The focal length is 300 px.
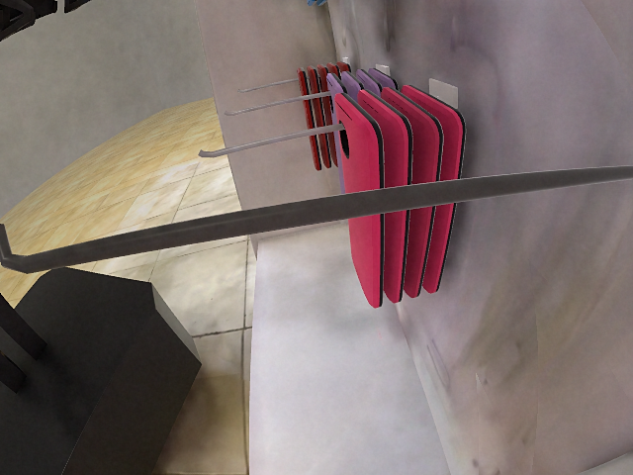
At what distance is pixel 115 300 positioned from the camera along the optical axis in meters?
0.531

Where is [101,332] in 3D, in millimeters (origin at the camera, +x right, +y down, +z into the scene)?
(-418, 185, 461)

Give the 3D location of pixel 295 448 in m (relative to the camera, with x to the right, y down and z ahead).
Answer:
(-0.023, 0.228, 0.270)

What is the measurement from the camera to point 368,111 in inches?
6.70

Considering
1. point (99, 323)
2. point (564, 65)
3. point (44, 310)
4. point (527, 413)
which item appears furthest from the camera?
point (44, 310)

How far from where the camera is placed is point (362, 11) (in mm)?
258

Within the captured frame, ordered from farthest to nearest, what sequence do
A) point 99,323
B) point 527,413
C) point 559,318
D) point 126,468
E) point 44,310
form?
point 44,310 → point 99,323 → point 126,468 → point 527,413 → point 559,318

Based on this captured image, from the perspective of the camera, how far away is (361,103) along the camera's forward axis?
0.181 metres

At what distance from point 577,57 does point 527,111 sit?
3.9 cm

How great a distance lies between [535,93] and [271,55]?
17.39 inches

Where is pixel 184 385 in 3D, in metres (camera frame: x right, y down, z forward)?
(-0.286, 0.320, 0.556)

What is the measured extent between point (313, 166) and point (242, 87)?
0.197 meters

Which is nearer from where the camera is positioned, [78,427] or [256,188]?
[78,427]

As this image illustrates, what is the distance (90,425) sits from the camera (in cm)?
31.5

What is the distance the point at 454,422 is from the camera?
25.8 cm

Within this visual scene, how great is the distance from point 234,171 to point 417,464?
21.18 inches

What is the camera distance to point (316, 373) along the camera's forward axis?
35.2 cm

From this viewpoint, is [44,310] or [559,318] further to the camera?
[44,310]

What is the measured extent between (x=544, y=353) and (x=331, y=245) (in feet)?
1.563

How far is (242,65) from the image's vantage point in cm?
43.1

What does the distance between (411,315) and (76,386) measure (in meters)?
0.570

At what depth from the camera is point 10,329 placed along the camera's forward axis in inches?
14.19
